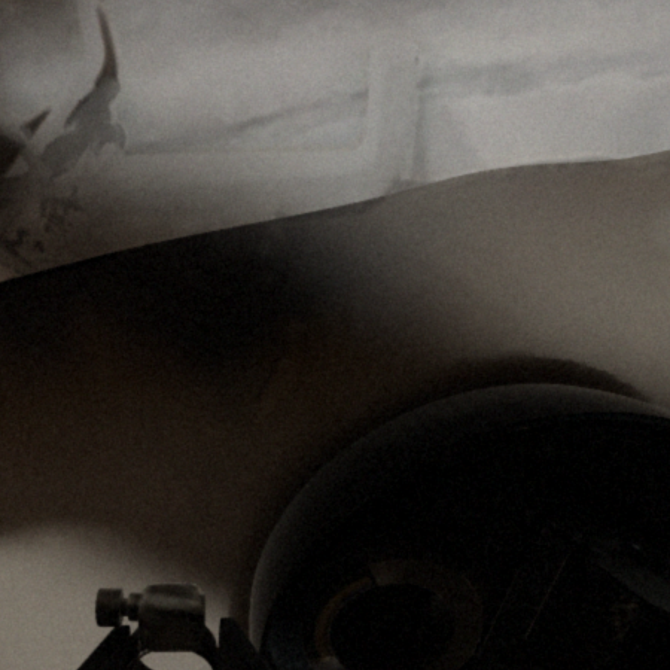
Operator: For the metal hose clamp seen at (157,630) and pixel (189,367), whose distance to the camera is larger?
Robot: pixel (189,367)
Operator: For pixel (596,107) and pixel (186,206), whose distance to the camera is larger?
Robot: pixel (596,107)
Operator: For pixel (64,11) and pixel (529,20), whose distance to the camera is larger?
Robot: pixel (529,20)
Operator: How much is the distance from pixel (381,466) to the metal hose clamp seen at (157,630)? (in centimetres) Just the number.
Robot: 7.0
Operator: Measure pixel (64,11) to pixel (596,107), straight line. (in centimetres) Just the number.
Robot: 12.0
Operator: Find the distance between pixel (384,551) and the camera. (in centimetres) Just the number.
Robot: 14.1
